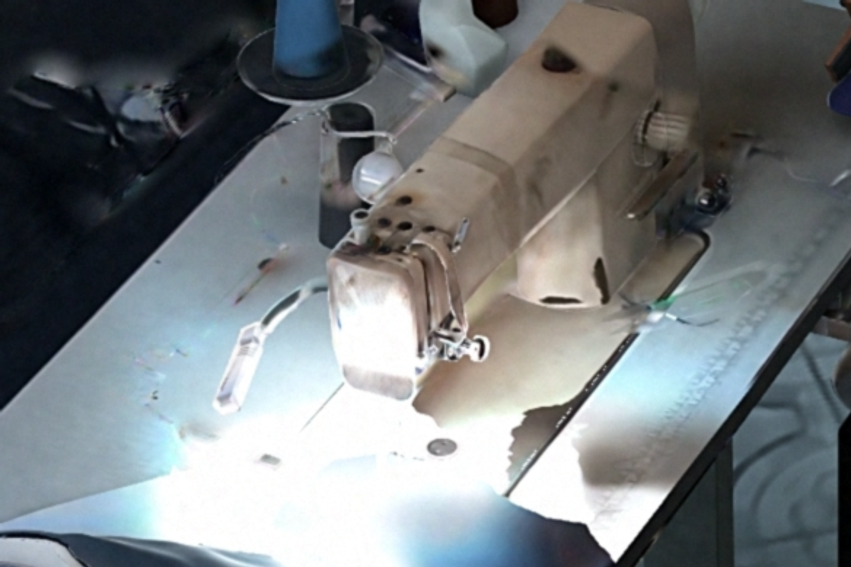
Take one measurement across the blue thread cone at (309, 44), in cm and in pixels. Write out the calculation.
Physical size ≈ 5.9 cm
Edges: (273, 44), (345, 44)
Apparent size = 345 - 273 = 72 px
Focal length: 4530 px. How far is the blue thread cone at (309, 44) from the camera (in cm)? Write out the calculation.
Depth = focal length · physical size / apparent size = 4530 · 5.9 / 72 = 371.2 cm
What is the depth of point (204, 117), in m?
4.27
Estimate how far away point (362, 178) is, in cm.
349.5
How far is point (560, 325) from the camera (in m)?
3.64
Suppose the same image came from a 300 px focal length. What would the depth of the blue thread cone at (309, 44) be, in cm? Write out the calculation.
Depth = focal length · physical size / apparent size = 300 · 5.9 / 72 = 24.6 cm
